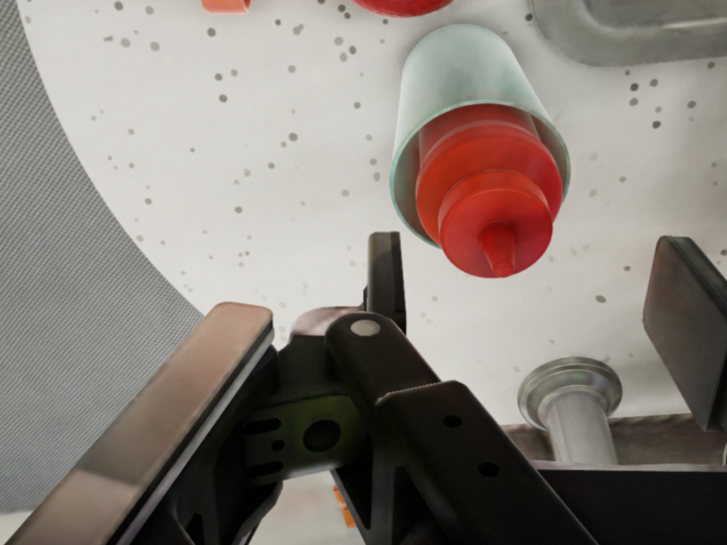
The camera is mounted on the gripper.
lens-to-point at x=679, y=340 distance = 15.2 cm
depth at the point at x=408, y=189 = 23.6 cm
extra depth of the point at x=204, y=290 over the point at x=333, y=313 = 18.7 cm
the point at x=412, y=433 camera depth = 9.6 cm
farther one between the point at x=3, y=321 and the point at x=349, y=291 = the point at x=3, y=321
